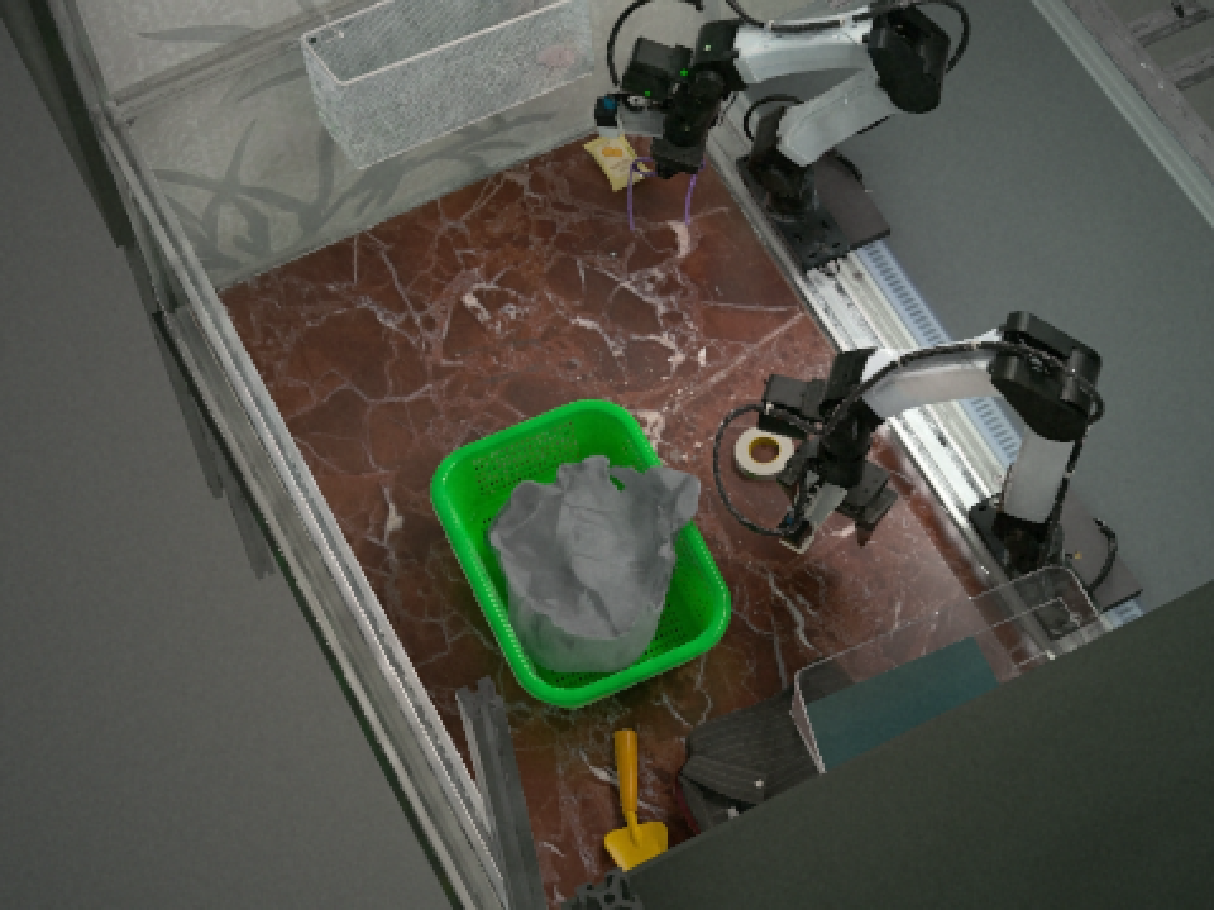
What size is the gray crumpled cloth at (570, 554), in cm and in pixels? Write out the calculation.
Actual span ≈ 23.6 cm
Edges: (488, 527), (667, 587)
Apparent span = √((667 - 488)² + (587 - 527)²) = 189 px
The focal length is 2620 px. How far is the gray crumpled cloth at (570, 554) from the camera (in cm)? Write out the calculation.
Distance from the camera = focal length × actual span / apparent span = 2620 × 23.6 / 189 = 327.2 cm
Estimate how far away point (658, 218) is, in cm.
346.3
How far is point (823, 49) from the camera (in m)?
3.126
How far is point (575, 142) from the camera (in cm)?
353.8
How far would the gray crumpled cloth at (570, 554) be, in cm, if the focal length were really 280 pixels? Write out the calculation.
Distance from the camera = focal length × actual span / apparent span = 280 × 23.6 / 189 = 35.0 cm
